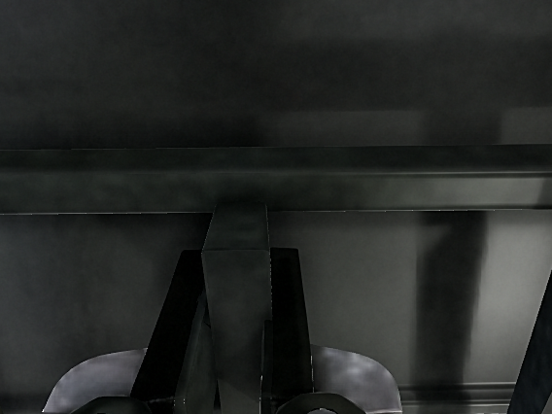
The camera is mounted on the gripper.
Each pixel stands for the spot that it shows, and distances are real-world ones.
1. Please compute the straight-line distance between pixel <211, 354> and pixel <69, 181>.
That's roughly 3.5cm.
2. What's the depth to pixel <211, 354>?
It's about 8.0cm away.
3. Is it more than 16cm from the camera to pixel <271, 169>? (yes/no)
No
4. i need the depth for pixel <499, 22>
The camera is 8.7cm from pixel <499, 22>.
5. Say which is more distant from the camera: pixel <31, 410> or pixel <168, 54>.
Pixel <31, 410> is the farther one.
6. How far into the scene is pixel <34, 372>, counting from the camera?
The camera is 12.3cm from pixel <34, 372>.
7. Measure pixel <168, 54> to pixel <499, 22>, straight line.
Just about 5.9cm.
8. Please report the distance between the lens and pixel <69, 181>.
Somewhere near 7.6cm.
